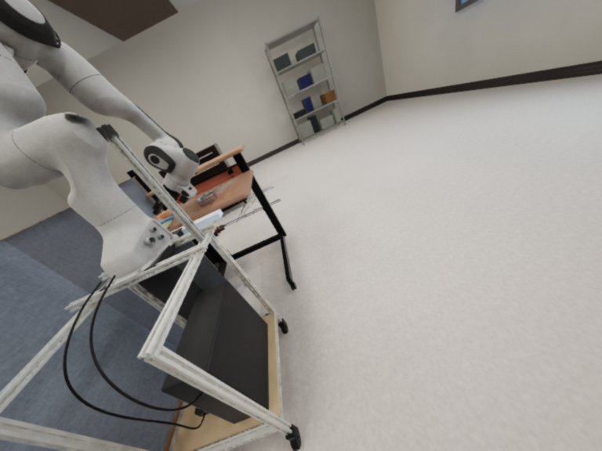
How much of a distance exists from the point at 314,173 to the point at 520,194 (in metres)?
1.870

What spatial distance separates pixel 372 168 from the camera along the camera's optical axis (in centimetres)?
195.7

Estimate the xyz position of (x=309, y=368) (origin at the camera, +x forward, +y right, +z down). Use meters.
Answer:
(0.757, 0.033, 0.568)

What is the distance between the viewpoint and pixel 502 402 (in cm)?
51.6

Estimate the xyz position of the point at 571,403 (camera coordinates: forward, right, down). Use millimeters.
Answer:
(475, 673, 443)

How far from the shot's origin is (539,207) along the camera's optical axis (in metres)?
0.916

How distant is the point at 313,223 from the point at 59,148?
132.4cm

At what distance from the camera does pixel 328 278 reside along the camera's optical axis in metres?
1.073

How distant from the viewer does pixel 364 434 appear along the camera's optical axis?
1.855 feet

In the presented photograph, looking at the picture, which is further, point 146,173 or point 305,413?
point 305,413

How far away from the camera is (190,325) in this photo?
0.552 m

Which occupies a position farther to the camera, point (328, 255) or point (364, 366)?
point (328, 255)

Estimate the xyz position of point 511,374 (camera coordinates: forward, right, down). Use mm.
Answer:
(548, 604, 428)

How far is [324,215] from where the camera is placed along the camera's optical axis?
5.273 ft

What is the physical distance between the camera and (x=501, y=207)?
99.9cm

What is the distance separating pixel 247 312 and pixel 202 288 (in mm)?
178

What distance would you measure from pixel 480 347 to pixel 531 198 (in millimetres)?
875

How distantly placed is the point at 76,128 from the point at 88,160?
7.2 cm

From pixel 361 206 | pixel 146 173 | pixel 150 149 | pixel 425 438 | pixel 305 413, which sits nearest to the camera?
pixel 146 173

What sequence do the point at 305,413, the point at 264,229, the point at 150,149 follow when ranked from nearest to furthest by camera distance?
the point at 305,413, the point at 150,149, the point at 264,229

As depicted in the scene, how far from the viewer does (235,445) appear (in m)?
0.555

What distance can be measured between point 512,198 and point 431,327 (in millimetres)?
885
